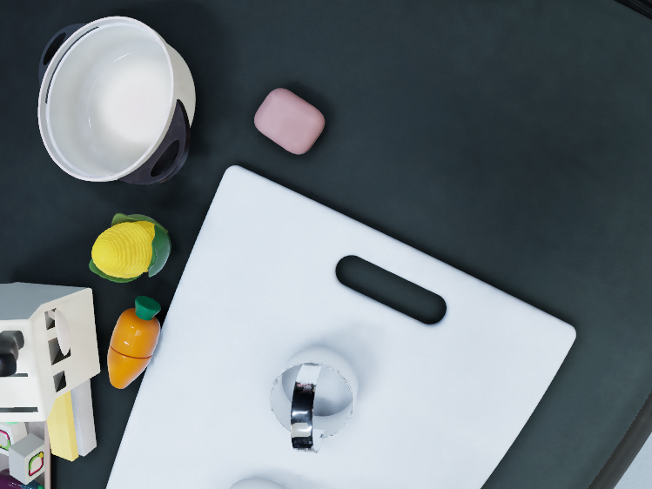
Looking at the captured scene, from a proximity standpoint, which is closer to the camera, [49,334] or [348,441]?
[49,334]

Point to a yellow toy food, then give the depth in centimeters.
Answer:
(145, 239), 28.8 centimeters

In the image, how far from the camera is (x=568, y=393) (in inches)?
12.14

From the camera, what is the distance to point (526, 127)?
0.294 metres

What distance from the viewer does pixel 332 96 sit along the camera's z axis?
0.309 m

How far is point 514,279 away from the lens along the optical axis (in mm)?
306

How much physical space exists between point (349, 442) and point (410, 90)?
9.96 inches

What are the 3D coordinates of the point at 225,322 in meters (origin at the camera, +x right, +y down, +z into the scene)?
(-0.071, 0.056, 0.327)

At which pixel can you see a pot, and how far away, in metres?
(120, 107), 0.328 metres

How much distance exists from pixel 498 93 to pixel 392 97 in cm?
7.4

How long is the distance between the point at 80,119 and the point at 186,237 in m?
0.131

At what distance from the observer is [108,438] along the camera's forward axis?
36.7cm

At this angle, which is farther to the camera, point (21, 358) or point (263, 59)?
point (263, 59)

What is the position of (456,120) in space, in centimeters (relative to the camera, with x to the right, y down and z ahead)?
(8.8, -8.3, 30.0)

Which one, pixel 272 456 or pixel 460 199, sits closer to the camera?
pixel 460 199

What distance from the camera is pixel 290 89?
313mm

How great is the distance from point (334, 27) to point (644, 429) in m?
0.396

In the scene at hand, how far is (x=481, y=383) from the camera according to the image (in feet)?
1.007

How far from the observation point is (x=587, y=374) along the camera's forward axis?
1.001 ft
